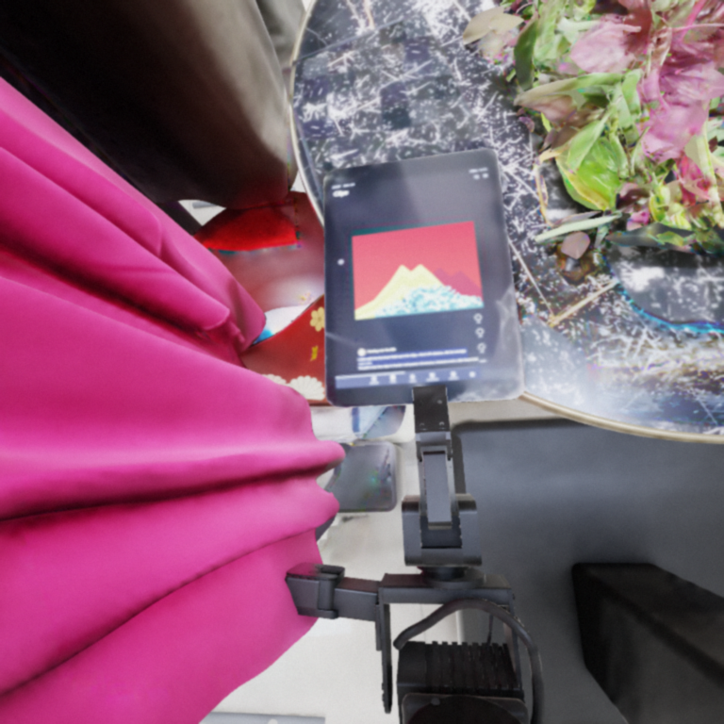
- The leaf at x=697, y=219 nearer to the lens than point x=378, y=14?
- Yes.
- What's the depth of the black tablet at x=406, y=233 in this frame in centimetres?
- 39.2 centimeters.
- the depth at the purple salad leaves at x=708, y=79 in centimetres?
- 32.4 centimeters.
- Tell me the distance from the viewpoint to point x=499, y=314. I need it in centimetres.
- 35.9 centimeters.
- Measure how far the black tablet at x=406, y=233 and the leaf at x=697, y=219 are from each other. I need it in centimetres.
- 23.5 centimeters.
- So which is further, point x=684, y=621 or point x=433, y=384?
- Point x=684, y=621.
